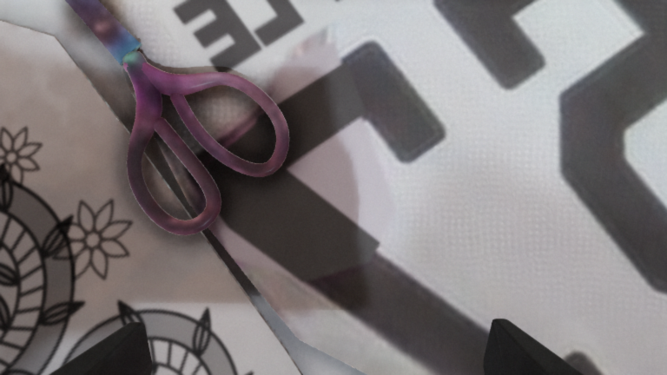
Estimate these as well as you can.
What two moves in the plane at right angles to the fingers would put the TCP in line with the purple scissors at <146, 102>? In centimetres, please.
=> left: 6.4, up: 2.7
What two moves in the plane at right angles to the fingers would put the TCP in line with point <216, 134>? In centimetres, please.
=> left: 4.1, up: 1.3
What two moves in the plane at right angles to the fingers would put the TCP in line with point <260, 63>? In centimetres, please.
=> left: 2.5, up: 3.6
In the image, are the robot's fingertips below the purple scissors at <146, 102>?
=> yes
